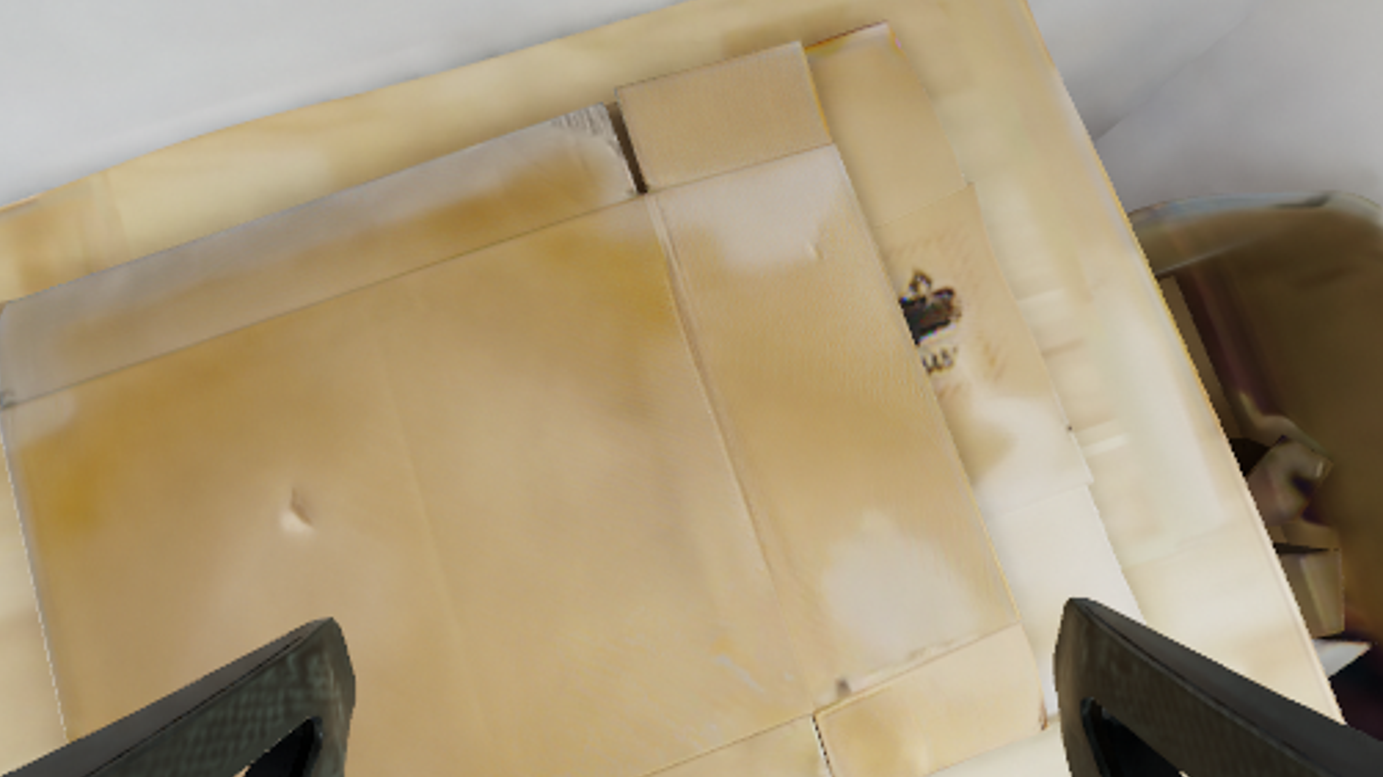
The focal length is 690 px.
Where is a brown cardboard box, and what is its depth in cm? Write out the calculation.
Position in the image: (574, 530)
Edge pixels: (60, 709), (927, 379)
Size in pixels = sqrt((927 - 60)^2 + (709 - 379)^2) = 928 px
Physical size ≈ 47.0 cm
Distance = focal length * physical size / size in pixels = 690 * 47.0 / 928 = 34.9 cm
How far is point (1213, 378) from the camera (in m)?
0.970
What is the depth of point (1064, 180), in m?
0.430
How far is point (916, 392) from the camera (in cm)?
38.0
